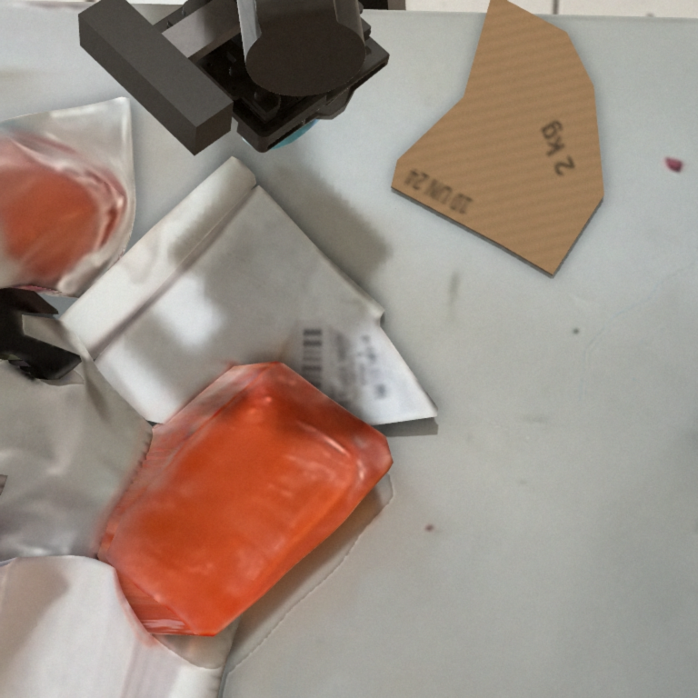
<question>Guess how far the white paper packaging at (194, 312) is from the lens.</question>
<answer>That's 91.4cm.</answer>
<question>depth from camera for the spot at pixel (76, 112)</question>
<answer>Depth: 92.7cm.</answer>
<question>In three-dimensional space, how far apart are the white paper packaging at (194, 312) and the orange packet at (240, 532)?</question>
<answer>I get 16.3cm.</answer>
